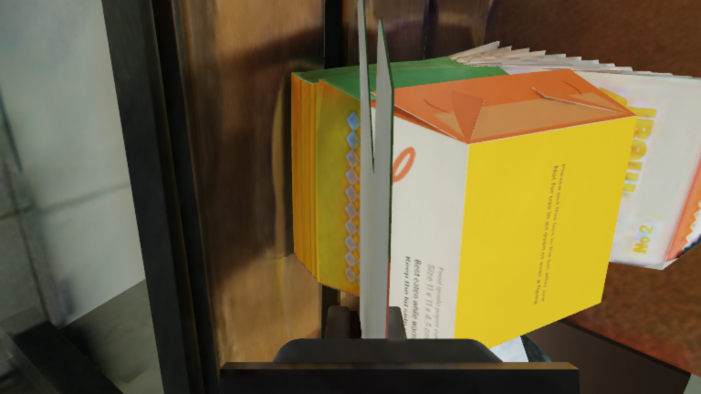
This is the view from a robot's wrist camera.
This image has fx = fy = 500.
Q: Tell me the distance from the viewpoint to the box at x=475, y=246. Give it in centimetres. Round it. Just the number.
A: 18
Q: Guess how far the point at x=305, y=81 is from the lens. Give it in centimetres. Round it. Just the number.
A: 25
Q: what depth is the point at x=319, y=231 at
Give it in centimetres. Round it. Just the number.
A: 26
